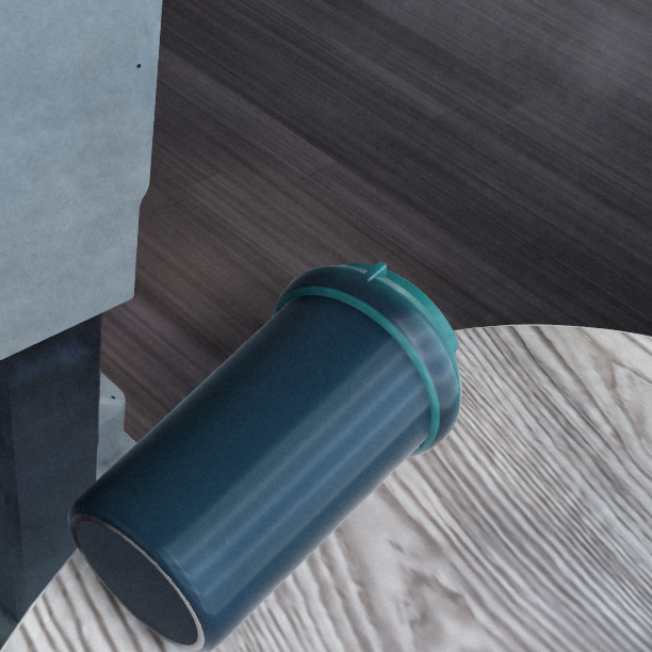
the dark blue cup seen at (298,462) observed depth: 26 centimeters.
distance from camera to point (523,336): 44 centimeters.
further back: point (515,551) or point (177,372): Point (177,372).
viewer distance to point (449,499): 35 centimeters.
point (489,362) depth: 41 centimeters.
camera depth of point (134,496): 24 centimeters.
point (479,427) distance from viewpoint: 38 centimeters.
